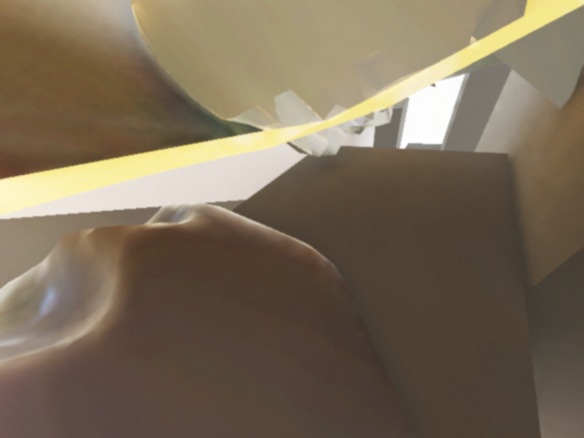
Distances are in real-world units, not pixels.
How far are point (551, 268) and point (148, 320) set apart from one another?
2.39 inches

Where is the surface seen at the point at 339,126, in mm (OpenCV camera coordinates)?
(19, -38, 73)

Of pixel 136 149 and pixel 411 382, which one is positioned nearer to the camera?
pixel 411 382

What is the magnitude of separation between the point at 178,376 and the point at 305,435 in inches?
0.54

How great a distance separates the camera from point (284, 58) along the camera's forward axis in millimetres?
42

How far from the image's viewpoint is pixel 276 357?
0.073 feet

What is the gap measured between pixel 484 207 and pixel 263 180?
0.499ft

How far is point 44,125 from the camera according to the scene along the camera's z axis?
1.59 inches

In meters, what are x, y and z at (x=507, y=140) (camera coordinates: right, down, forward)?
(0.089, -0.033, 0.074)

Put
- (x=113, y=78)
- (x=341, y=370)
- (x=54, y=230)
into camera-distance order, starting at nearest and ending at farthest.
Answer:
1. (x=341, y=370)
2. (x=113, y=78)
3. (x=54, y=230)

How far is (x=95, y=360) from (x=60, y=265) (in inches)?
1.12

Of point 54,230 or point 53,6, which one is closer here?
point 53,6

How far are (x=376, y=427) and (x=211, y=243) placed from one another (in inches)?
1.34

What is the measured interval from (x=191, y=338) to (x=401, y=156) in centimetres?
9.2

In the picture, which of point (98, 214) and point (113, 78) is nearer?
point (113, 78)

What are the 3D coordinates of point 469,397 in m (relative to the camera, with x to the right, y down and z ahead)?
(0.024, 0.024, 0.024)

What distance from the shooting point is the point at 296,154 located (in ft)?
0.71

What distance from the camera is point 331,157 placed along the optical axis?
0.300 ft

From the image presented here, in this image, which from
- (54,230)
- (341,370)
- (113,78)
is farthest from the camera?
(54,230)

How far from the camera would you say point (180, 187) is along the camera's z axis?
4.13 inches

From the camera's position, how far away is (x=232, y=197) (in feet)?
0.47

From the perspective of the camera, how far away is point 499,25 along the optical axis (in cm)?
3.9

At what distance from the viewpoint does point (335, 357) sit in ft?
0.08
